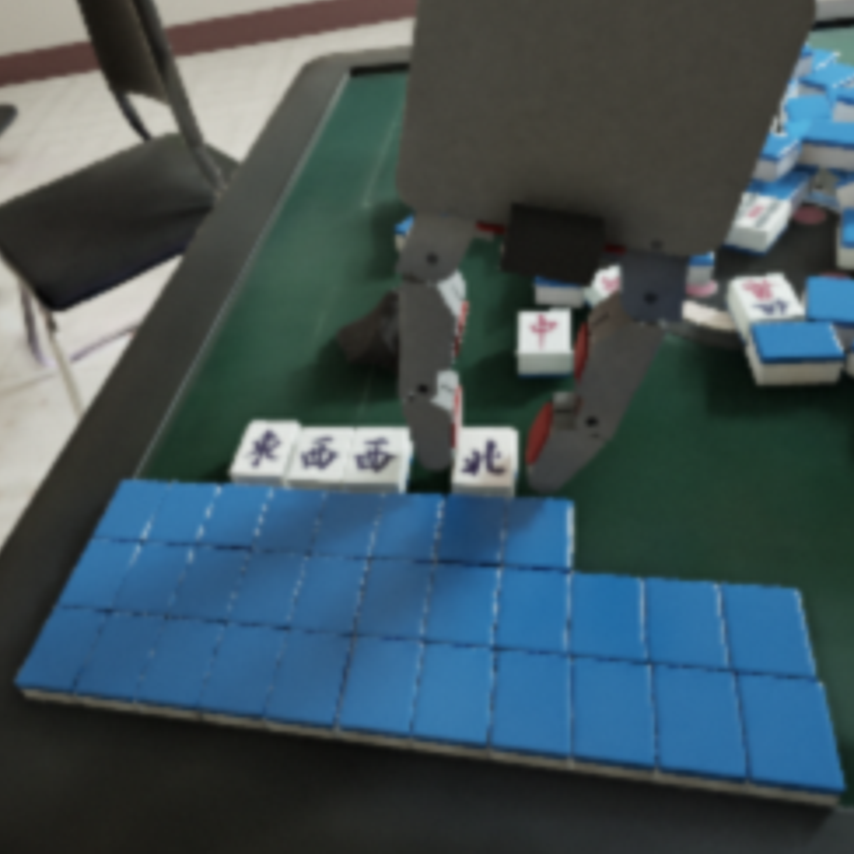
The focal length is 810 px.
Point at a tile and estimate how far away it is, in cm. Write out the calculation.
Position in the image: (376, 705)
Opposite edges: (373, 741), (385, 641)
Span in pixels = sqrt((385 - 373)^2 + (741 - 641)^2) = 101 px
Actual span ≈ 4.6 cm
Depth = focal length * actual span / span in pixels = 810 * 4.6 / 101 = 36.9 cm
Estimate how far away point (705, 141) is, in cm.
32.3
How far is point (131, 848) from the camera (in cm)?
35.8
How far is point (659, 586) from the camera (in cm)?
38.9
